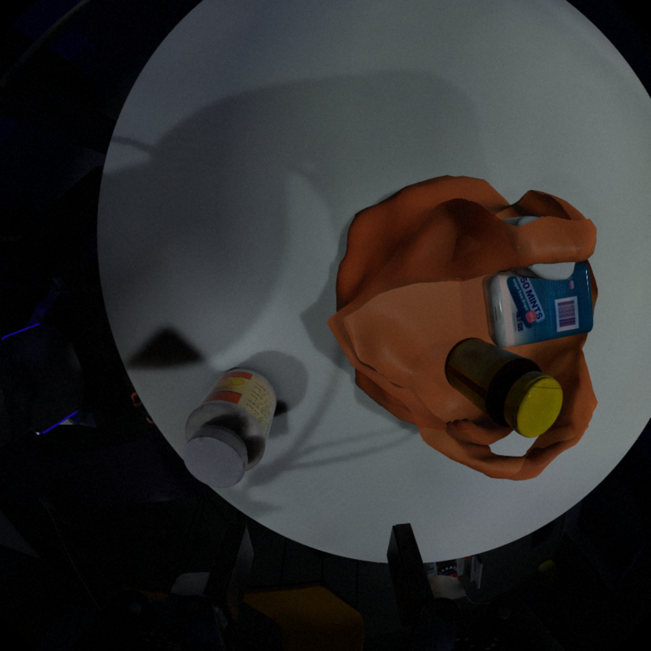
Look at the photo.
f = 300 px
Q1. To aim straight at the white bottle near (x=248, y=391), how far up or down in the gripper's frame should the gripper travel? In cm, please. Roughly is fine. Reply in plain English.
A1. Offset is 2 centimetres up.

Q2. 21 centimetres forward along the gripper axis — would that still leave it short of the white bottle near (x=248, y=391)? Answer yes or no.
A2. No

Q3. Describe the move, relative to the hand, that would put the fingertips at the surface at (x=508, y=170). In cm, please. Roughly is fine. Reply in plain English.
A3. I'd say 17 centimetres right, 21 centimetres up and 15 centimetres forward.

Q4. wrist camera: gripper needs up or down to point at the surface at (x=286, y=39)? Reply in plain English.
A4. Direction: up.

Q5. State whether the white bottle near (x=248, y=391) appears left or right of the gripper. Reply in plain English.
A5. Pretty sure it's left.

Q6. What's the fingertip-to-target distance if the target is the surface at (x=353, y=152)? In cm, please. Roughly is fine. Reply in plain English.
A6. About 25 centimetres from the surface at (x=353, y=152).

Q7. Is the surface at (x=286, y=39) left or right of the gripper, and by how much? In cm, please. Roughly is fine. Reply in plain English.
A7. For the surface at (x=286, y=39): 3 centimetres left.

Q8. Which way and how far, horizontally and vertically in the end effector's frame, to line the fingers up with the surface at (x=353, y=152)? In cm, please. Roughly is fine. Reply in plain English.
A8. The in-plane displacement from the gripper axis to the surface at (x=353, y=152) amounts to 2 centimetres right and 20 centimetres up.

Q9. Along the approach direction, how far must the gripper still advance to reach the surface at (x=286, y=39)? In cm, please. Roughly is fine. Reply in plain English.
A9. Roughly 14 centimetres ahead of the tips.

